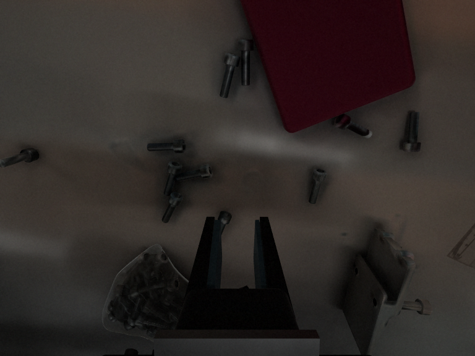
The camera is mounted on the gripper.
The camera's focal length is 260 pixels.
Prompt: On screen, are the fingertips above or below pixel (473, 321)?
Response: The fingertips appear above pixel (473, 321) in the photo.

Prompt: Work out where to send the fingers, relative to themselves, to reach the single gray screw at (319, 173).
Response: The gripper-frame move from the fingertips to the single gray screw at (319, 173) is 5.7 cm right, 1.1 cm up and 5.3 cm forward.

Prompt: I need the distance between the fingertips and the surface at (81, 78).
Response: The separation between the fingertips and the surface at (81, 78) measures 14.7 cm.

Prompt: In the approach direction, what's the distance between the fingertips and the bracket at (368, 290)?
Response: Along the tool axis, the bracket at (368, 290) sits beyond the tool tip by 1.6 cm.

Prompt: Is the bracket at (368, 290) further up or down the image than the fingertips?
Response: The bracket at (368, 290) is further down in the image.

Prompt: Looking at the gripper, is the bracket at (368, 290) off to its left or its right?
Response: From the hand's current position, the bracket at (368, 290) is to the right.

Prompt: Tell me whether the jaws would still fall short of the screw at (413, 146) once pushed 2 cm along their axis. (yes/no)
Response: yes

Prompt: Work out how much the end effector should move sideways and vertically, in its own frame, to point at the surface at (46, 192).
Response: The alignment correction needed for the surface at (46, 192) in the gripper frame is 14.6 cm left and 1.2 cm down.

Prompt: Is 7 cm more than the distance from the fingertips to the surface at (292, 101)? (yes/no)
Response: no

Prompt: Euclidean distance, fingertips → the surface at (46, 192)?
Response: From the end effector fingertips to the surface at (46, 192) it is 15.9 cm.

